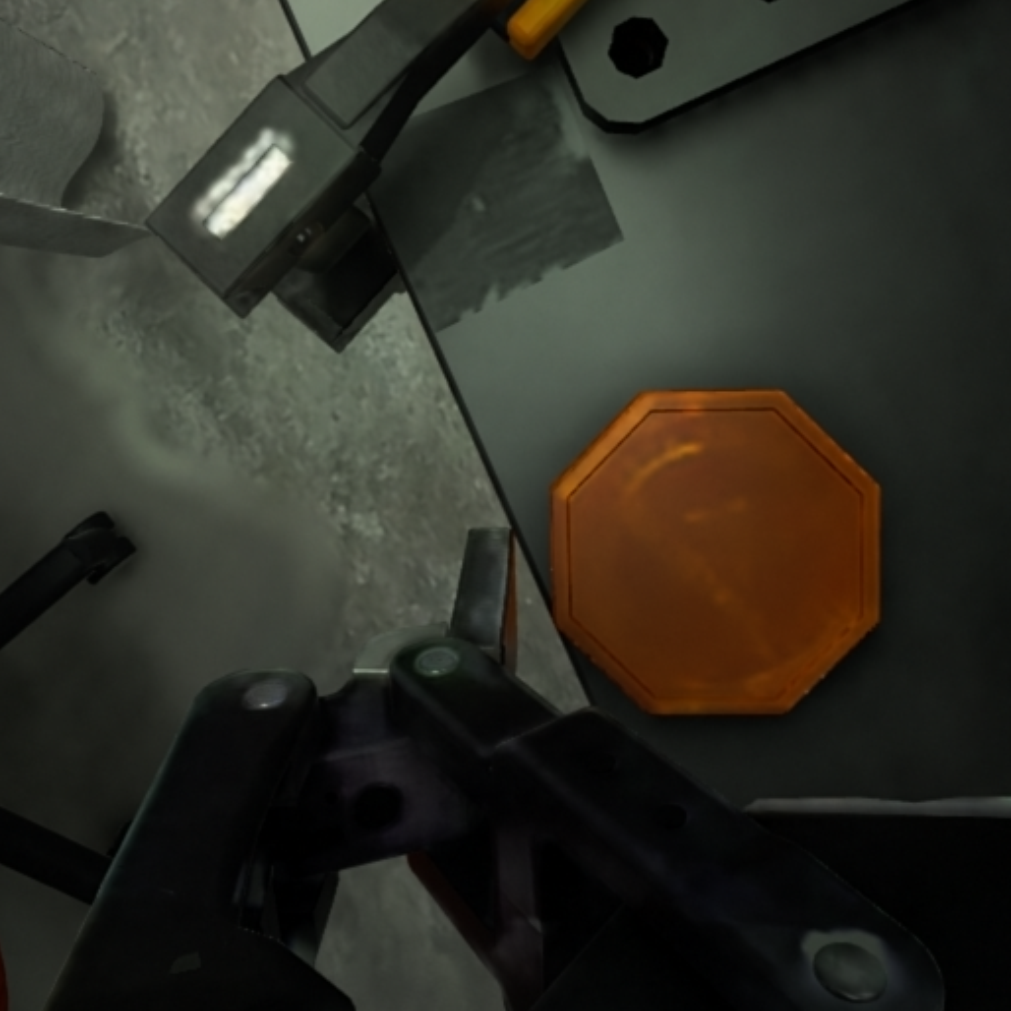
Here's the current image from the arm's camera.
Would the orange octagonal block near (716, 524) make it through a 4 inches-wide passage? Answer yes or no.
Yes.
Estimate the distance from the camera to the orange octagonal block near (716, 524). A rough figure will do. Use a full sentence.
The distance between the lens and the orange octagonal block near (716, 524) is 8 inches.
